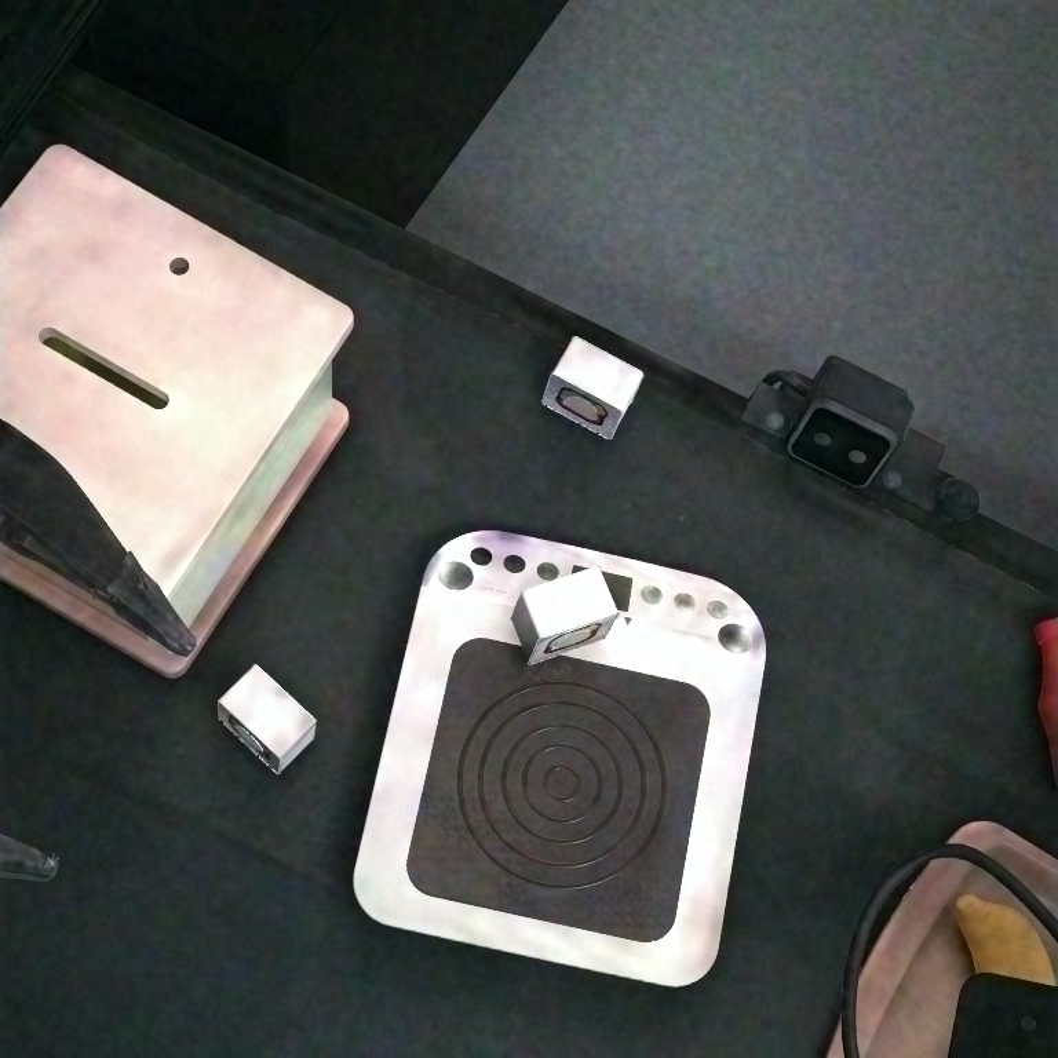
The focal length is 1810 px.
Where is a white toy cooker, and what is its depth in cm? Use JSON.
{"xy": [515, 820], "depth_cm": 76.0}
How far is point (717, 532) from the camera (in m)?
0.848
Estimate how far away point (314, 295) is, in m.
0.743
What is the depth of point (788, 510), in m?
0.855
